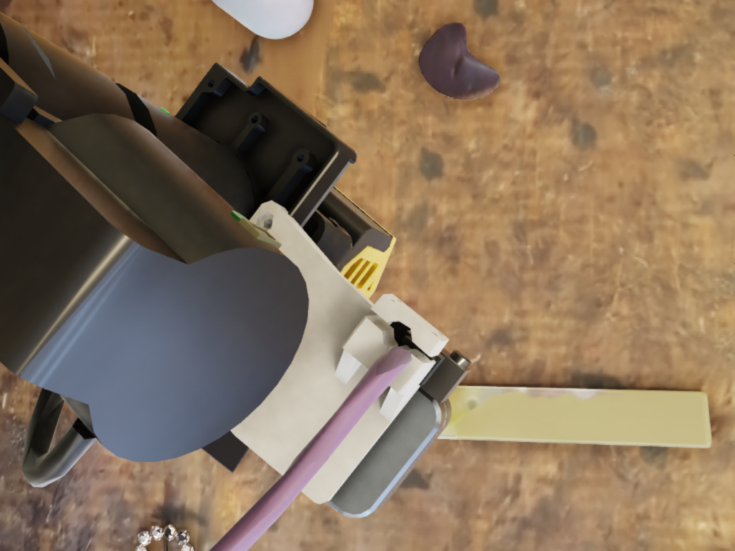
Of the spot at <37, 187> and the silver rhinestone buckle located at <169, 529>, the one nearer the lens is the spot at <37, 187>.
Of the spot at <446, 301> and the spot at <202, 386>, the lower depth value goes to the spot at <202, 386>.
The distance from the camera to the pale yellow-green strip located at <604, 410> exceeds that to the spot at <65, 289> by 233 millimeters.
Along the camera's viewing axis, the spot at <216, 482> is 565 millimeters out.
The z-distance from the camera to the spot at <152, 258> is 290 millimeters.
